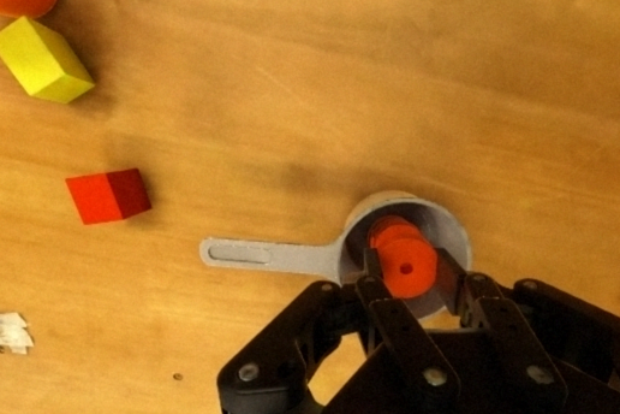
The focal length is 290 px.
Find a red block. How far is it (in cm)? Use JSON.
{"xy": [129, 200], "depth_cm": 20.6}
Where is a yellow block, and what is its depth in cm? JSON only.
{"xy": [27, 57], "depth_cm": 17.3}
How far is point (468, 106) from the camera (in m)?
0.211
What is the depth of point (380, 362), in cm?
8.3
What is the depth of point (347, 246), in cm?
23.5
